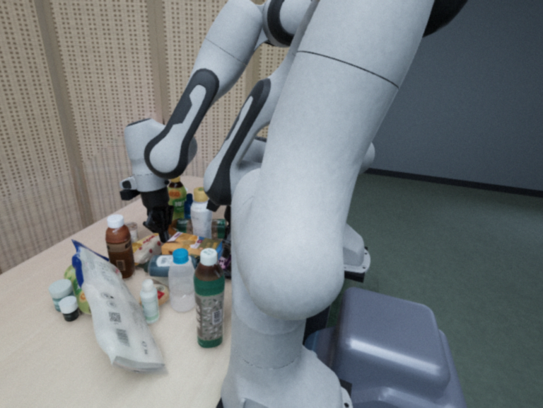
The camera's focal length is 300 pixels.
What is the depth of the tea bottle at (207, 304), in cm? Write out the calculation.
Real size: about 5.5 cm
Endpoints: (195, 305), (223, 303)
Size in the image = sqrt((223 - 195)^2 + (305 - 303)^2) = 28 px
Depth = focal length * real size / size in the image = 300 * 5.5 / 28 = 58.9 cm
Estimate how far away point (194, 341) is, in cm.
62.7
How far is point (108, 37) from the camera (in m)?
1.399
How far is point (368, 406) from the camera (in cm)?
61.1
